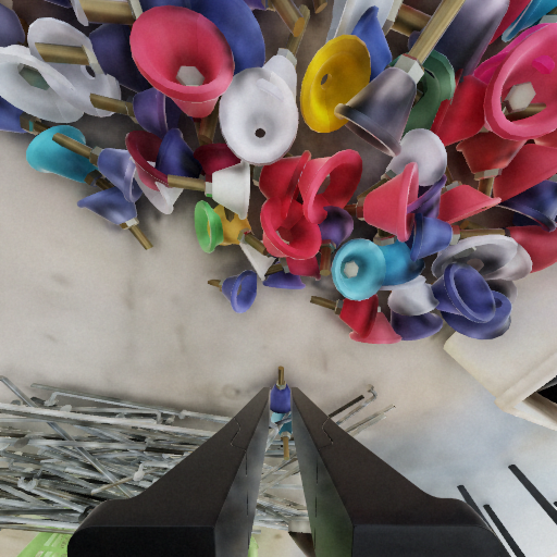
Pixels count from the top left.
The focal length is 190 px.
quick check: the spot at pixel (26, 378) or the spot at pixel (72, 45) closer to cam? The spot at pixel (72, 45).
Taking depth into account, what's the distance between the spot at pixel (251, 0) and the pinkish-red flared cup at (514, 76)? Give it in cm. About 8.4 centimeters.
Depth estimate for the pinkish-red flared cup at (514, 76), please. Give it in cm. About 5.8 centimeters.
Identify the one closer to the camera: the spot at pixel (403, 348) or the red flared cup at (299, 234). The red flared cup at (299, 234).
From the camera's point of view, how much farther is the spot at pixel (263, 487) than the spot at pixel (251, 0)? Give it in cm. About 8.4 centimeters.
